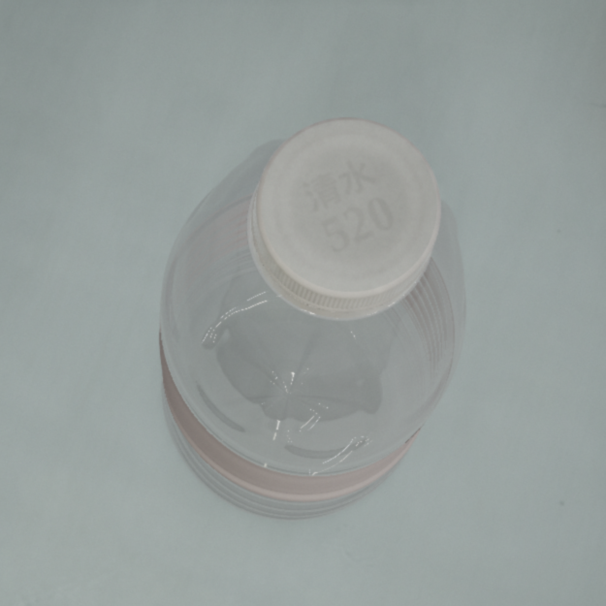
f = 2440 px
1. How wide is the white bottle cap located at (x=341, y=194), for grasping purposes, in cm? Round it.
3
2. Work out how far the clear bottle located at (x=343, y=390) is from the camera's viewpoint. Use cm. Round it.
46
